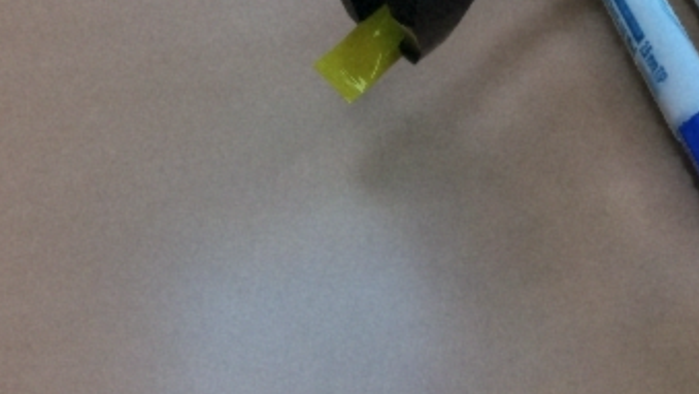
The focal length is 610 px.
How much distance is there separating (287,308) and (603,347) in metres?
0.091

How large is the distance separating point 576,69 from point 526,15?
0.112 ft

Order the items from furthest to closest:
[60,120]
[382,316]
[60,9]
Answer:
[60,9] → [60,120] → [382,316]

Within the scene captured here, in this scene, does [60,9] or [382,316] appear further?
[60,9]

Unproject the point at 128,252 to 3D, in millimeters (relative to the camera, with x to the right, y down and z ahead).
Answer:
(-73, 19, 199)

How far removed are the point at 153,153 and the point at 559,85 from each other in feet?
0.495

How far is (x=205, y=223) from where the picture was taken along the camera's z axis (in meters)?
0.203

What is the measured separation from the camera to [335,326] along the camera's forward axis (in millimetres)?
178

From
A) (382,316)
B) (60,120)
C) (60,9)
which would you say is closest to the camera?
(382,316)

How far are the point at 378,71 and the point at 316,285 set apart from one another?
0.067m

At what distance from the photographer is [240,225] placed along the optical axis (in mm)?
202

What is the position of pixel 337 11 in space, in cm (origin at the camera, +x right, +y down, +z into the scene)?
(-0.5, -7.8, 26.1)

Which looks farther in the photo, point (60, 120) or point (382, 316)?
point (60, 120)

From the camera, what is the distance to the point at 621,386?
0.163m

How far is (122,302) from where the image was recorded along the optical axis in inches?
7.41

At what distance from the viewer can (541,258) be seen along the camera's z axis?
0.187 metres

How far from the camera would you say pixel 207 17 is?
10.46 inches

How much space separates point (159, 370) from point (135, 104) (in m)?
0.112

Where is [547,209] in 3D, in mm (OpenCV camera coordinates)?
(63, 4, 197)

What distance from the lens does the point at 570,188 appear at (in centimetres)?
20.1

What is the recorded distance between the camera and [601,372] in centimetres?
16.6

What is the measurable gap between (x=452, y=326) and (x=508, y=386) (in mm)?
22
